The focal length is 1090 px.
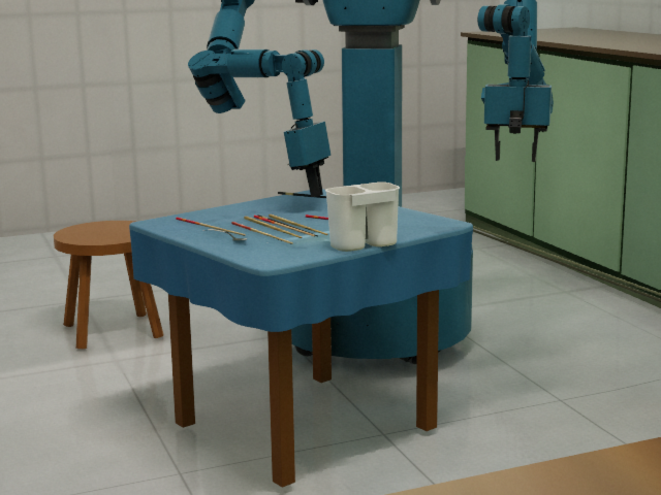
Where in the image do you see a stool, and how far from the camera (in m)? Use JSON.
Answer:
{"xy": [85, 233], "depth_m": 3.176}

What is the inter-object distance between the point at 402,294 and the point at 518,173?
1.837m

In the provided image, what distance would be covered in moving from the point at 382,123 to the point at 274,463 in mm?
1012

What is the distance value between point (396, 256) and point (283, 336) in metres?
0.296

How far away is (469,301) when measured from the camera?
117.81 inches

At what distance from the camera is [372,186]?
2286mm

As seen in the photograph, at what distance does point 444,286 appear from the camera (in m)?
2.398

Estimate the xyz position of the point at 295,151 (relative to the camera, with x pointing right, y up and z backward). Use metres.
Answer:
(-0.079, 0.221, -2.482)

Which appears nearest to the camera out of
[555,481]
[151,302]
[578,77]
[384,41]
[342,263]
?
[555,481]

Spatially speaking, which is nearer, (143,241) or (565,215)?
(143,241)

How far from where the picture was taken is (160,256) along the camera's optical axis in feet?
7.852

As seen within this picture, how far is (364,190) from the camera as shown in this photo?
87.50 inches

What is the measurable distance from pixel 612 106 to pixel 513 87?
121.3 cm

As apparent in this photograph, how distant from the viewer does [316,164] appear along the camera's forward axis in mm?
2535

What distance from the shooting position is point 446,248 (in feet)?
7.788

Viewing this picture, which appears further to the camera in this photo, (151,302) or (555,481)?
(151,302)

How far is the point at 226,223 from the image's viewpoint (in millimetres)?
2470

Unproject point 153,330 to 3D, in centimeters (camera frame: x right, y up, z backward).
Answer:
(-52.0, -24.4, -318.8)
